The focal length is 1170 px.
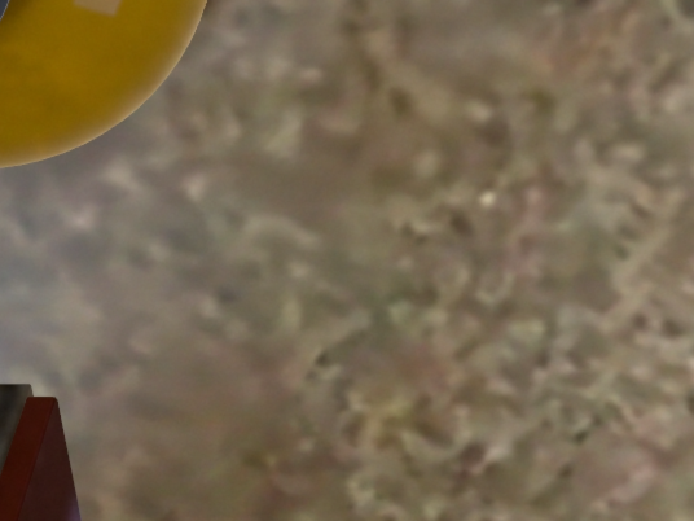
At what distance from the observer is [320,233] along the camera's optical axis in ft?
0.806

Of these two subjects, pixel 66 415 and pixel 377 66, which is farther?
pixel 66 415

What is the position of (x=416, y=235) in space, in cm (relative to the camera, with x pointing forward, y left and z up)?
(24.6, -1.5, 0.5)

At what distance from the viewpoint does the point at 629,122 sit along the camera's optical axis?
238 millimetres

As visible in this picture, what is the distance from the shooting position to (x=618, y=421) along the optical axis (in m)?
0.259

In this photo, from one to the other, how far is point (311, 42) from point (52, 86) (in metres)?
0.074

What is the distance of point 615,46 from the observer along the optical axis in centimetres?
23.3

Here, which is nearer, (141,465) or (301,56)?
(301,56)

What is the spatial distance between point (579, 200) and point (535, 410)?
4.8cm

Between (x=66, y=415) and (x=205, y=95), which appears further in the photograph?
(x=66, y=415)

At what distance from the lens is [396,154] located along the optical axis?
0.789 feet

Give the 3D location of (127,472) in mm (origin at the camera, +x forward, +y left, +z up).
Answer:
(263, 49, -47)

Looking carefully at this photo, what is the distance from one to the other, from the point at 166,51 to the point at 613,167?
101mm

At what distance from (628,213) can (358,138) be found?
5.9 centimetres

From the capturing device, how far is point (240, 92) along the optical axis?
236mm

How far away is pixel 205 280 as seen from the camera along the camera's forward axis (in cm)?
24.9

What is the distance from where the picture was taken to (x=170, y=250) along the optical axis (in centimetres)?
24.7

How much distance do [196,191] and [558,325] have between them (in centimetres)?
8.2

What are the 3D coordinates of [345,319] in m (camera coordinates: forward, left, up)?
(0.252, 0.000, -0.013)

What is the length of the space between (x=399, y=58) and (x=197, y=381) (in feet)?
0.270

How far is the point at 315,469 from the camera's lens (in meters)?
0.263
